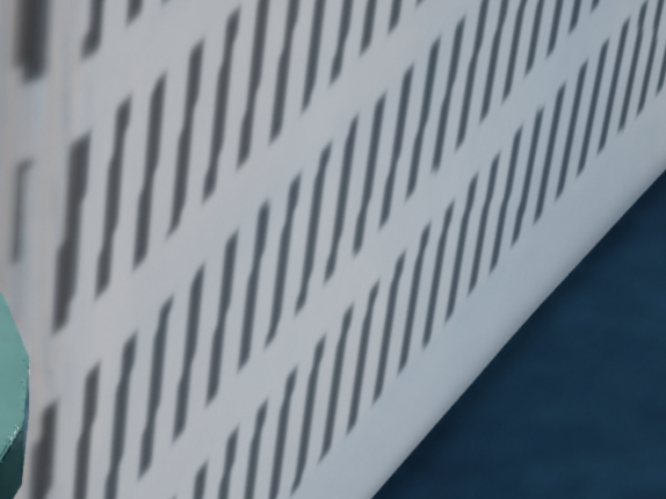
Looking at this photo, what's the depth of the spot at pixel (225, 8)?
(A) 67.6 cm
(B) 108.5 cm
A
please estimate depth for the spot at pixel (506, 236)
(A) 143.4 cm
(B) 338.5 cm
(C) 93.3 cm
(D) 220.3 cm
C
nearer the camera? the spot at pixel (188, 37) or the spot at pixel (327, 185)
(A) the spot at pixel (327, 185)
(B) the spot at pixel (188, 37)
B
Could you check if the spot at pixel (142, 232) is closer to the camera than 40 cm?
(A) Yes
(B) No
B
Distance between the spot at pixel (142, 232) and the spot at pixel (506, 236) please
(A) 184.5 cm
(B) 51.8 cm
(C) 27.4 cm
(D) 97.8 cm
C
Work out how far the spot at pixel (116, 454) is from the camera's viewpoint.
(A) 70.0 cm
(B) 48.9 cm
A
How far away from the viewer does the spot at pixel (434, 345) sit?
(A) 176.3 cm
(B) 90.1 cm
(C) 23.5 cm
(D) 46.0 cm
B
